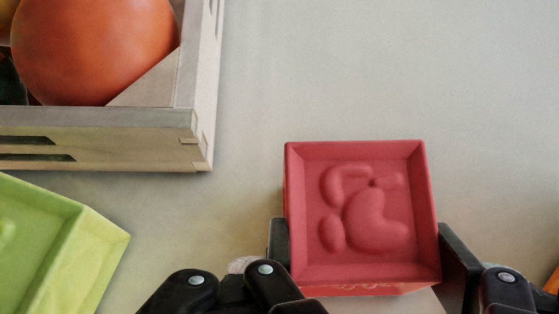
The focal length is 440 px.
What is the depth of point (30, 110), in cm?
17.1
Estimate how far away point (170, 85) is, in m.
0.175
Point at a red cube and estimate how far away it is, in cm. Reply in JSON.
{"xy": [366, 213], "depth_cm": 15.7}
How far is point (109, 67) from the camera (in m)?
0.170
